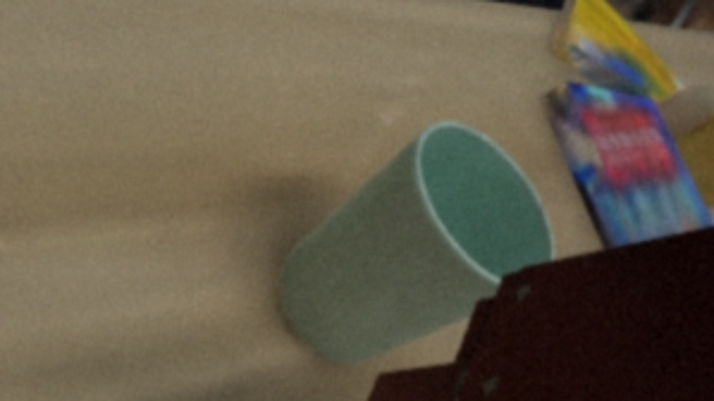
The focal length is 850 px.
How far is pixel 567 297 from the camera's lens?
8.15 inches

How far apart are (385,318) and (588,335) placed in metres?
0.173

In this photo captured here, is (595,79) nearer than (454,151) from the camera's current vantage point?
No

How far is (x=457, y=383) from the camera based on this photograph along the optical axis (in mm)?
223

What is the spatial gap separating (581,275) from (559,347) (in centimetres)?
1.9

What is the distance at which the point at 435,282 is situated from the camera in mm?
338

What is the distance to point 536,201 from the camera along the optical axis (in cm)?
38.3

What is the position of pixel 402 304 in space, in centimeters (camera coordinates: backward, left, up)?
(-35.2, -1.8, -4.3)

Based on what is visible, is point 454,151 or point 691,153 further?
point 691,153

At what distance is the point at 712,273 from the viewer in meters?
0.177

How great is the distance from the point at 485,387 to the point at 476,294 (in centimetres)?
13.1

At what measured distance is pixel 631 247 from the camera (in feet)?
0.657

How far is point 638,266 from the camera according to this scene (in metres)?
0.195

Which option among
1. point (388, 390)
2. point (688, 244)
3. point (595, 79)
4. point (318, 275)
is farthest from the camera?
point (595, 79)

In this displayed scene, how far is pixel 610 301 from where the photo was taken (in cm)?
19.5

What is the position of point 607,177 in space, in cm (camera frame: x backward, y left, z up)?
(-63.8, -17.7, 1.5)
